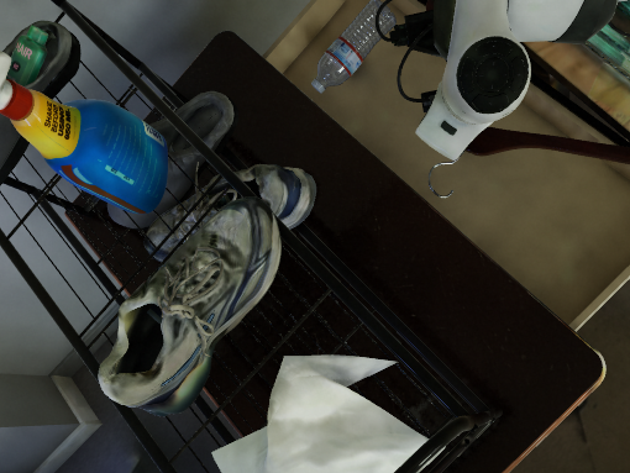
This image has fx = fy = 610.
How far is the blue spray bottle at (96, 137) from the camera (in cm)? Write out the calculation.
Physical span ≈ 10.1 cm
Endpoints: (73, 185), (113, 103)
Span in the image = sqrt((113 - 73)^2 + (185 - 103)^2) = 91 px
Depth = focal length * physical span / span in the image = 610 * 10.1 / 91 = 67.7 cm
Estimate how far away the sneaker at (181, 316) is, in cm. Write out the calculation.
Physical span ≈ 25.9 cm
Endpoints: (124, 404), (259, 198)
Span in the image = sqrt((259 - 124)^2 + (404 - 198)^2) = 246 px
Depth = focal length * physical span / span in the image = 610 * 25.9 / 246 = 64.2 cm
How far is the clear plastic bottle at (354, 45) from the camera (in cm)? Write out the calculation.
Physical span ≈ 6.1 cm
Endpoints: (341, 34), (366, 56)
Span in the image = sqrt((366 - 341)^2 + (56 - 34)^2) = 33 px
Depth = focal length * physical span / span in the image = 610 * 6.1 / 33 = 112.8 cm
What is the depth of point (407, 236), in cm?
97.8
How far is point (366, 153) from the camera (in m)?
1.024
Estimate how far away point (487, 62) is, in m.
0.586
